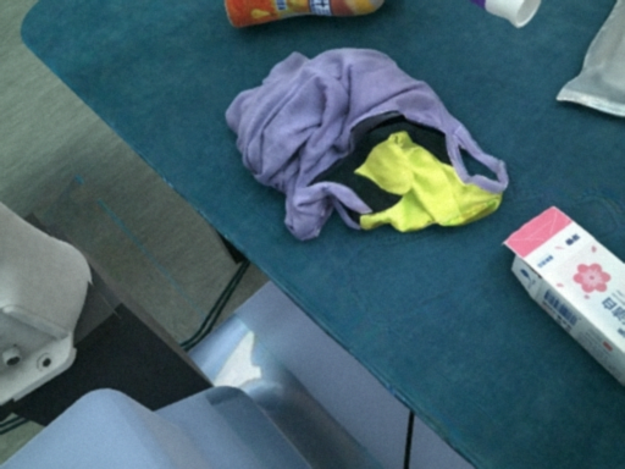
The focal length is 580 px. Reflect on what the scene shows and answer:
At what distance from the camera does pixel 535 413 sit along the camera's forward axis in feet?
1.467

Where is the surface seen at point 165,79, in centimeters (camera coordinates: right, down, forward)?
(-18.0, -18.9, 71.5)

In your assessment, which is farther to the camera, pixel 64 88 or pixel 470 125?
pixel 64 88

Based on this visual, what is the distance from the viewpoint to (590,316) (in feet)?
1.434

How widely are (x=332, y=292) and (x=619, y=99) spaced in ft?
1.104

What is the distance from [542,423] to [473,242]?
16.4cm

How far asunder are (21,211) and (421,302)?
1406 mm

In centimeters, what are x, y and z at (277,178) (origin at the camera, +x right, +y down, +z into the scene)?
(-3.4, -5.4, 56.4)

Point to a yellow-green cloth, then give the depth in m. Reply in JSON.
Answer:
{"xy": [418, 166], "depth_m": 0.549}

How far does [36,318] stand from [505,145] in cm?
46.1

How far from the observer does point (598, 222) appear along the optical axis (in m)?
0.519

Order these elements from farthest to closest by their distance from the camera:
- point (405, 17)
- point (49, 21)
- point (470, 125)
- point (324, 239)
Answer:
1. point (49, 21)
2. point (405, 17)
3. point (470, 125)
4. point (324, 239)

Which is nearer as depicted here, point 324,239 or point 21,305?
point 21,305

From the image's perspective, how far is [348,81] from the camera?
0.551 m

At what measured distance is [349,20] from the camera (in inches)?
28.08

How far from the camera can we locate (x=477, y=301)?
50.1 cm

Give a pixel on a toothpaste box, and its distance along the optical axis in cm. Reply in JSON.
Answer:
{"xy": [581, 294], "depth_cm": 44.7}

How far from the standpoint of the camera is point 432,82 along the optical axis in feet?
2.094

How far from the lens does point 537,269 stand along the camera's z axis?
0.464 meters
